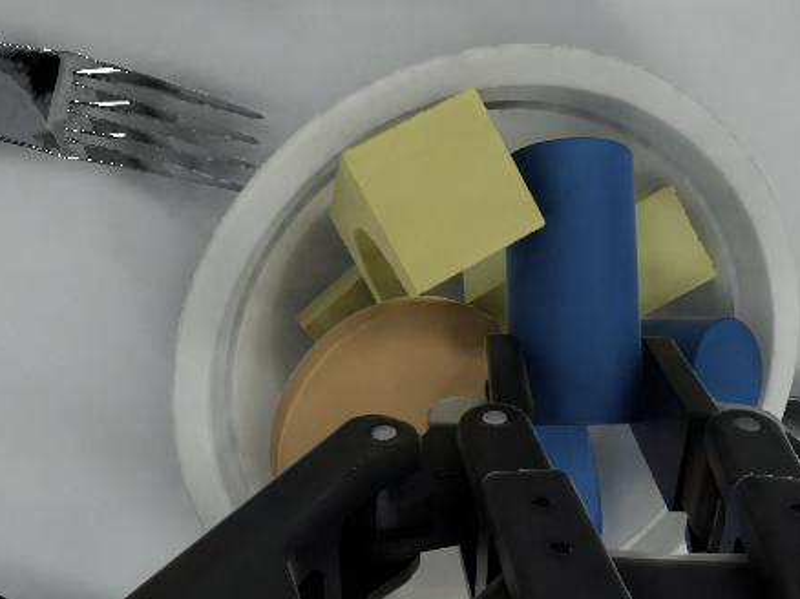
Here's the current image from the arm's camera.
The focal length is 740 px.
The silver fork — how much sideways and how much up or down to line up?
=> 13.3 cm left and 5.3 cm up
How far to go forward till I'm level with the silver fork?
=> Around 2.8 cm
